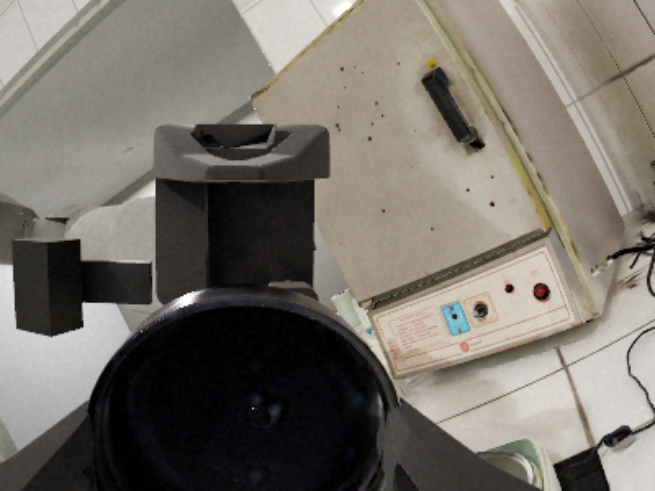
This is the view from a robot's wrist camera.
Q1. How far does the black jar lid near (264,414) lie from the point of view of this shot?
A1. I'd say 114 millimeters.

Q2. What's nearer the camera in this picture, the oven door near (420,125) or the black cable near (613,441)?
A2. The black cable is closer.

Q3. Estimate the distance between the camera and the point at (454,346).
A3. Looks like 753 millimeters.

